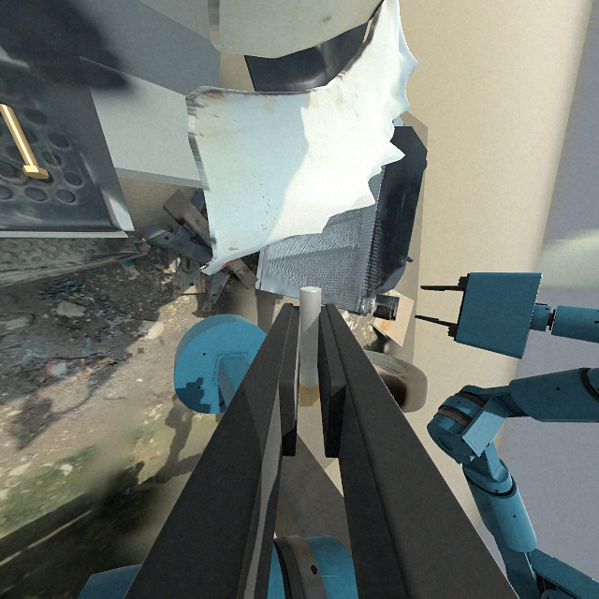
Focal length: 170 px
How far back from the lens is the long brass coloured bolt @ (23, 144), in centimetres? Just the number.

17.8

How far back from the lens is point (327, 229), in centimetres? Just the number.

73.0

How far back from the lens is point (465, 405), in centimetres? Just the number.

36.0

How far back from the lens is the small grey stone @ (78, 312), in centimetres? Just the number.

83.1

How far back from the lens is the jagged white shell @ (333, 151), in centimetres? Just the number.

14.3

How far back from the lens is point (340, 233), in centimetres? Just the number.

66.6

